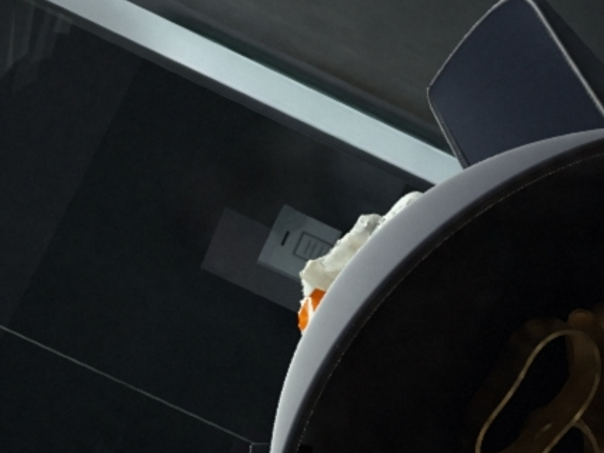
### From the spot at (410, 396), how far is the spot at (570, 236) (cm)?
They're about 6.6 centimetres apart.

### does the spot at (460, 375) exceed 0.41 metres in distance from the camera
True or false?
False

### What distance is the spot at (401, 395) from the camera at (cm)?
22.5 centimetres or so.

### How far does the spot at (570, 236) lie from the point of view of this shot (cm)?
22.2 centimetres from the camera.

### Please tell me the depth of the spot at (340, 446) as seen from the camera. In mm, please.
Looks like 221 millimetres.

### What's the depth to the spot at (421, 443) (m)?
The spot at (421, 443) sits about 0.231 metres away.

